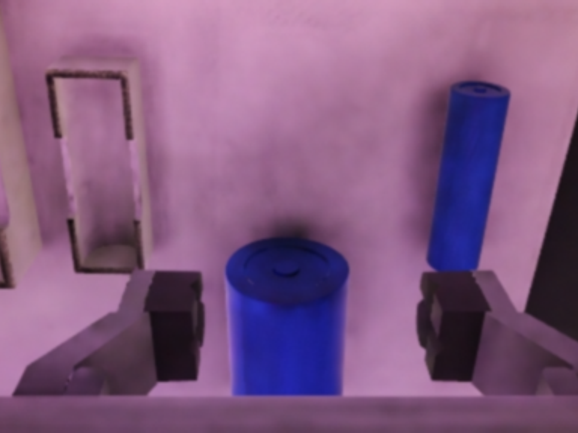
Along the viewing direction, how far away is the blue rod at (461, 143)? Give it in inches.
6 in.

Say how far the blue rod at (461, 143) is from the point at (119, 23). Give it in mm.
86 mm.

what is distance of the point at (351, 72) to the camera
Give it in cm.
15 cm.

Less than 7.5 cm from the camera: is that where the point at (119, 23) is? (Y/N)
N.

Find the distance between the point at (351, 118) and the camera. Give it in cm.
16 cm.

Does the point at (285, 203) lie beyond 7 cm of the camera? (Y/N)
Y.

